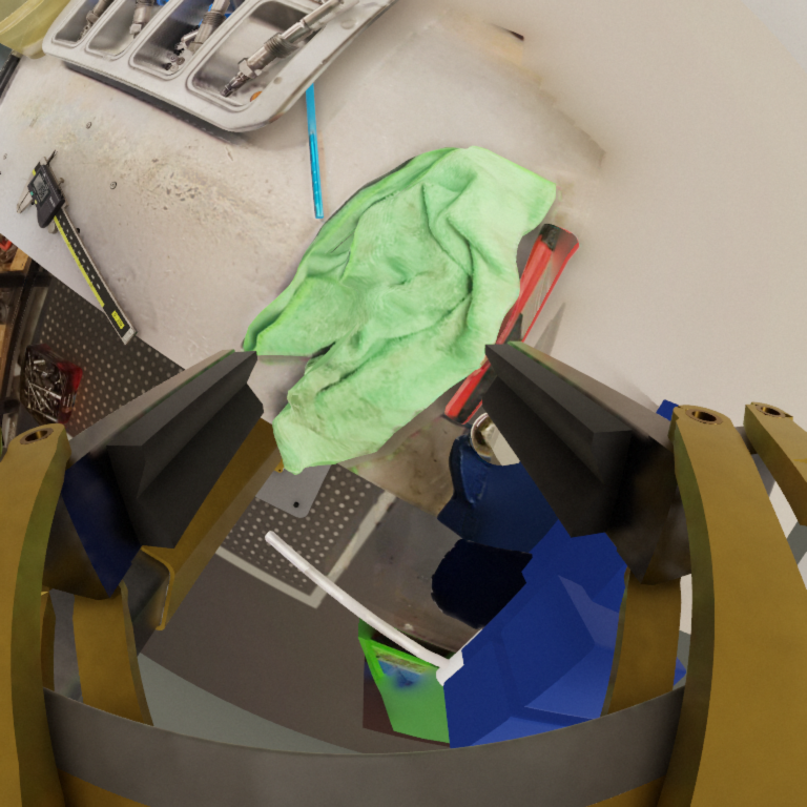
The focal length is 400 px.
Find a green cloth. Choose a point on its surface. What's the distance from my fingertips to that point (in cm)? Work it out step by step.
Where the fingertips would meet: at (371, 371), depth ≈ 12.8 cm
Green cloth: at (411, 260), depth ≈ 24.3 cm
Forward = object depth - fingertip depth = 24.3 - 12.8 = 11.5 cm
Right of the fingertips ≈ 1.5 cm
Down from the fingertips ≈ -8.0 cm
Straight-line distance = √(forward² + right² + down²) = √(11.5² + 1.5² + (-8.0)²) = 14.1 cm
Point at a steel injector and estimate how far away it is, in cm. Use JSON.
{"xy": [293, 37], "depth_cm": 18.8}
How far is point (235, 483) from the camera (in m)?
0.688
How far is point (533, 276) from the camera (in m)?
0.246
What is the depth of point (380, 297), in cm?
23.3
